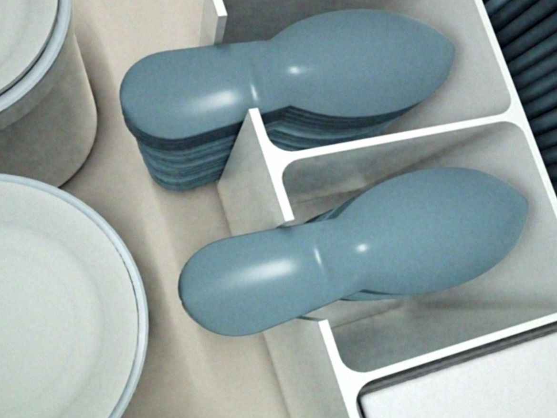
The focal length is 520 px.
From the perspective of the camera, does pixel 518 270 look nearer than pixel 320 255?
No

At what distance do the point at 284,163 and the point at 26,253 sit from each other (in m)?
0.098

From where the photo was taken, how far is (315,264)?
7.91 inches

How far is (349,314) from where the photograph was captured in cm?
33.4

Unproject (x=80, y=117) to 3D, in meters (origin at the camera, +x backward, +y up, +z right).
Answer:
(-0.266, 0.047, -0.101)

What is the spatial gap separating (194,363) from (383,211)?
0.169 metres

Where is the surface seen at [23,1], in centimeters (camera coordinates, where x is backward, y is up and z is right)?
(-19.7, 7.9, -9.7)

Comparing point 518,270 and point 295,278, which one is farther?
point 518,270

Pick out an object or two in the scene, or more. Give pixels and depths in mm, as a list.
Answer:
- blue grey spoon (349, 64): 215 mm
- dark blue chopstick (551, 0): 203 mm

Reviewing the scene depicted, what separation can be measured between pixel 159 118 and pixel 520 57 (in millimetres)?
159

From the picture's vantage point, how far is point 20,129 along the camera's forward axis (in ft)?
0.697

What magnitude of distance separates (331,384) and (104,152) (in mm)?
204

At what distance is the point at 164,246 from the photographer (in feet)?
1.046

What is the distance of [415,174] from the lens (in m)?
0.216

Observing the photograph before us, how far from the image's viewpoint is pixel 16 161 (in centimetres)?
23.9

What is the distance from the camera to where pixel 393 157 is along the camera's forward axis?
24.3 cm

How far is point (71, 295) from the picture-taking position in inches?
7.37

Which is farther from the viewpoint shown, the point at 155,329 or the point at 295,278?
the point at 155,329
